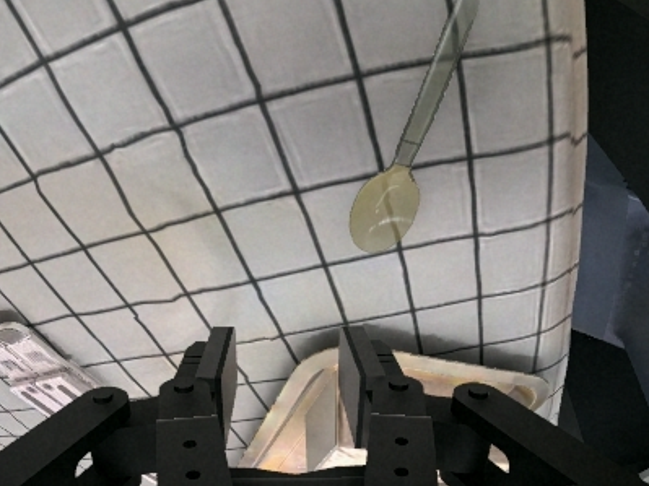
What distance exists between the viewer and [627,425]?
554mm

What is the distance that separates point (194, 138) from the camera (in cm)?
20.3

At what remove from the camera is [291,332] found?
0.955 feet

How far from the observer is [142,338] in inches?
11.55

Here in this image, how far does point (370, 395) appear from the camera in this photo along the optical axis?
121 millimetres

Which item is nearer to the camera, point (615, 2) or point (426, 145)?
point (426, 145)

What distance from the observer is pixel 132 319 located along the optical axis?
281 mm

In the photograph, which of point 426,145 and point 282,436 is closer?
point 426,145

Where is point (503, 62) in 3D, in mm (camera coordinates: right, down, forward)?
(69, -69, 179)

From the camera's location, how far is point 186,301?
0.271 meters

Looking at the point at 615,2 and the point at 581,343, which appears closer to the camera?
the point at 615,2

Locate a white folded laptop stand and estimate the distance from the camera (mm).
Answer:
(15, 340), 282 mm

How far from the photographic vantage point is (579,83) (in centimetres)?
19.8

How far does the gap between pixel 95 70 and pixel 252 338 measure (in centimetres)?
17.7

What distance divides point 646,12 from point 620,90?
2.87 inches

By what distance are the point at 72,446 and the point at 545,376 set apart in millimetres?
334

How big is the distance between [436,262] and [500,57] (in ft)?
0.370

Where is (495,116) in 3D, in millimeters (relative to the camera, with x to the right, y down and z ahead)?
(70, -52, 196)

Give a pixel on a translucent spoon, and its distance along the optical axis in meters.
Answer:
[379, 225], 0.232 meters
